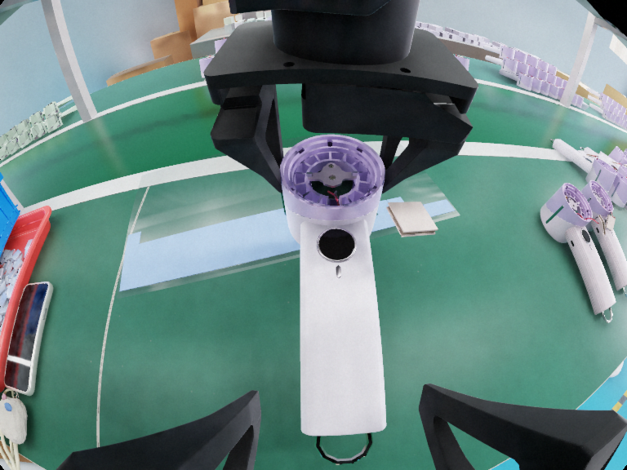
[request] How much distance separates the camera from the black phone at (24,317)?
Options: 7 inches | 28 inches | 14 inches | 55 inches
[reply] 7 inches
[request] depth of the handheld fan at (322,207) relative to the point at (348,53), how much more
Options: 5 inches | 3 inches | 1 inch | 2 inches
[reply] 3 inches
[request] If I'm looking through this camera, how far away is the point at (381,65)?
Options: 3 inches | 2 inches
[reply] 3 inches
